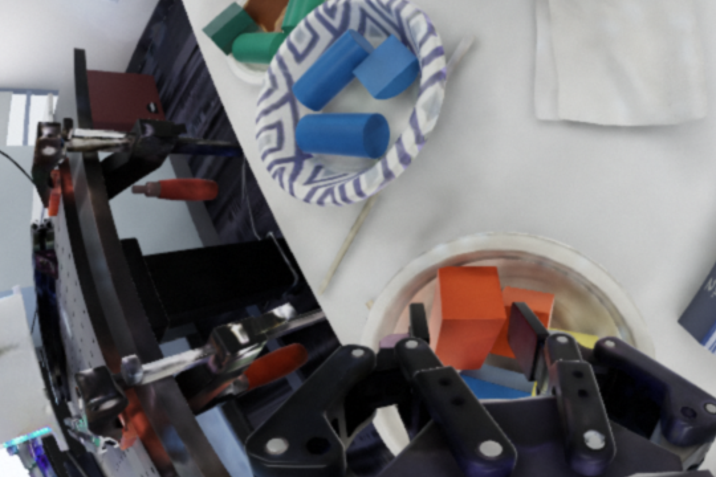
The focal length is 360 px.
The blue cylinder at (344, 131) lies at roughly 21.1 centimeters from the camera.
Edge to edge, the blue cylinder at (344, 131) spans 2.8 centimeters.
